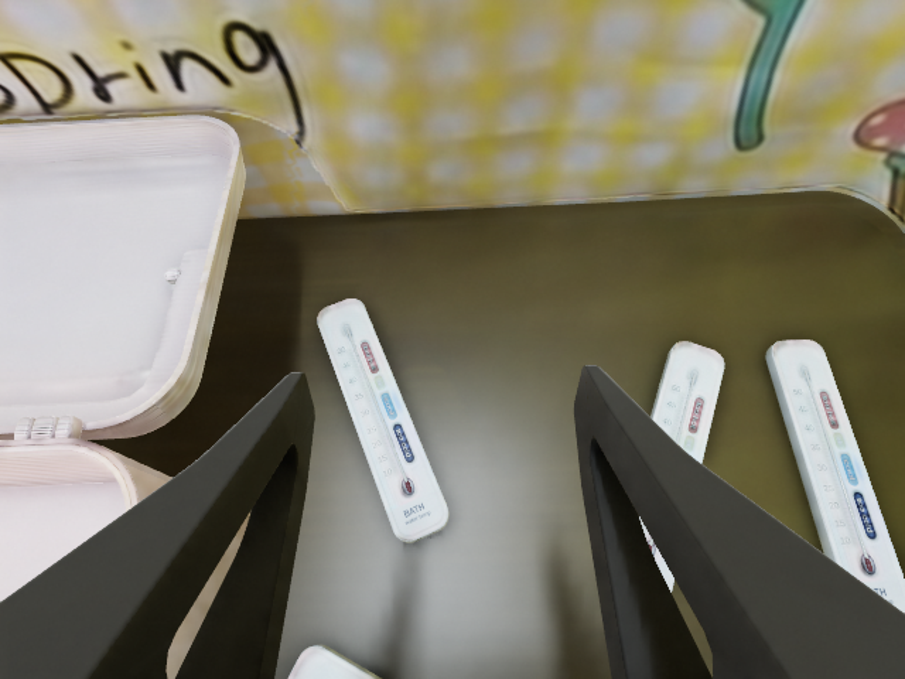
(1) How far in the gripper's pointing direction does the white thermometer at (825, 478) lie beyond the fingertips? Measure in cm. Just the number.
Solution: 7.7
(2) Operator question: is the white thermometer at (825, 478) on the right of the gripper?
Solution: yes
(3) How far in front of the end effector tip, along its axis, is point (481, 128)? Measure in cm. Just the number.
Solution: 21.3
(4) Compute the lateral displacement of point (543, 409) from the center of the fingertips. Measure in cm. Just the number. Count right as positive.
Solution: 5.4
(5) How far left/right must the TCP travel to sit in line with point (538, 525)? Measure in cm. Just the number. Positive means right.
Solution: 4.6
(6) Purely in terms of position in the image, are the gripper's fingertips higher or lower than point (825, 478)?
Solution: higher
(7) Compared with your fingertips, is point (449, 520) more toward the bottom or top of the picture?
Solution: bottom
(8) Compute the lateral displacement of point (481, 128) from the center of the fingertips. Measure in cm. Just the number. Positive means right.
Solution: 1.8
